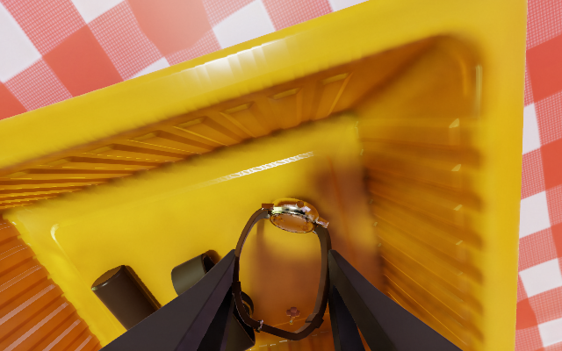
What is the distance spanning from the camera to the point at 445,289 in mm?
102

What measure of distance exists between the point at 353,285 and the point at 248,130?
7.0 centimetres

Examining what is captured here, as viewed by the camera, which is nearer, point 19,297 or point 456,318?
point 456,318

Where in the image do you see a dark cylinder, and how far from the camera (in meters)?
(133,307), 0.137 meters

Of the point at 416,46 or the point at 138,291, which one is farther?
the point at 138,291

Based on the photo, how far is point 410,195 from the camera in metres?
0.100

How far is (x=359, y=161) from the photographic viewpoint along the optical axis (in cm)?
12.5

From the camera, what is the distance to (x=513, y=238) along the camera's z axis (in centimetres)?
7.6

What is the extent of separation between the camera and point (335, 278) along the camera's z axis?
0.090 meters

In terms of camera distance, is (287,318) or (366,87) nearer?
(366,87)

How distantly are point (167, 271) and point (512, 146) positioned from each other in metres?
0.172

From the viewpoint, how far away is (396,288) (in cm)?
14.2

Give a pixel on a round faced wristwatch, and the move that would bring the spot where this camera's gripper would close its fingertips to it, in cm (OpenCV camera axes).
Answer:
[282,215], offset (0.0, -2.1, 0.1)

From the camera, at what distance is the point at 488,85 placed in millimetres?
62

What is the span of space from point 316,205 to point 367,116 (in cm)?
5.4

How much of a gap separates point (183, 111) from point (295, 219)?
70 millimetres

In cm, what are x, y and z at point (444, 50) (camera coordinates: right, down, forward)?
(4.5, -3.4, 6.4)

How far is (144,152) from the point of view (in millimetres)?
89

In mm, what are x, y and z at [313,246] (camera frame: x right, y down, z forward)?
(20, 43, 141)
